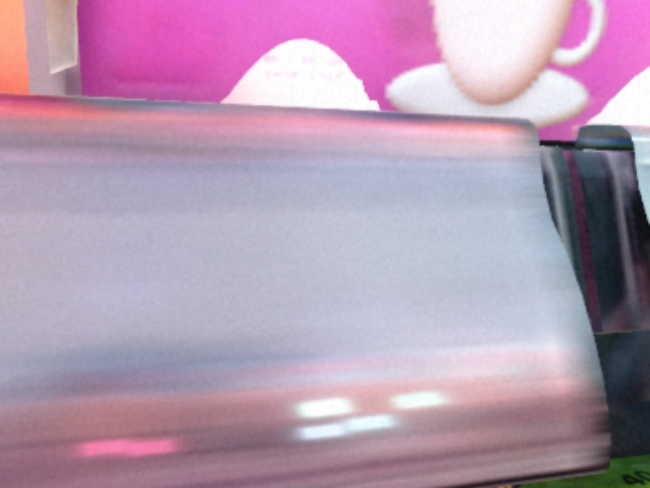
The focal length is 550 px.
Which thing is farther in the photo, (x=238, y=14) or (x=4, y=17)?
(x=238, y=14)

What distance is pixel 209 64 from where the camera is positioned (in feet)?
0.35

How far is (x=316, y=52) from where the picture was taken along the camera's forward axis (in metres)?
0.11

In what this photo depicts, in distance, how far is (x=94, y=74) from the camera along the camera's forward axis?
101 mm

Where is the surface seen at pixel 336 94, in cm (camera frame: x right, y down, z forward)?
(0.2, -3.0, 11.3)

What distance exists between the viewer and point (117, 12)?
9.9 centimetres

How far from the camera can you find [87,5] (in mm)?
98

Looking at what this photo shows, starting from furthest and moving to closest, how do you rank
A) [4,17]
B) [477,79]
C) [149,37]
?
1. [477,79]
2. [149,37]
3. [4,17]

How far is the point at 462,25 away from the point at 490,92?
0.01 meters

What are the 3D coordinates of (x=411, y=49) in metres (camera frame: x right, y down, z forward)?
(0.017, -0.040, 0.117)

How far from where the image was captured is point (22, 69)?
7.0 centimetres

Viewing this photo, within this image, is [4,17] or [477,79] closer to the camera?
[4,17]

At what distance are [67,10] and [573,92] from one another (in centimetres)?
10.5

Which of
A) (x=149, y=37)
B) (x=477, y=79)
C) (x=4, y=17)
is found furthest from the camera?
(x=477, y=79)

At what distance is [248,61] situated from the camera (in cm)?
10.8

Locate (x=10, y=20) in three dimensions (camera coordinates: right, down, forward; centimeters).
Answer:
(-4.1, -2.9, 6.8)

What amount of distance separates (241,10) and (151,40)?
0.02 meters

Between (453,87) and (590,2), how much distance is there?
0.03m

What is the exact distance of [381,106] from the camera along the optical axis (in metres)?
0.12

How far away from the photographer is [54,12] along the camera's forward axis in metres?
0.09

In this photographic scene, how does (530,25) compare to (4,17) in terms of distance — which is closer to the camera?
(4,17)

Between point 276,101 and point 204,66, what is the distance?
15 mm
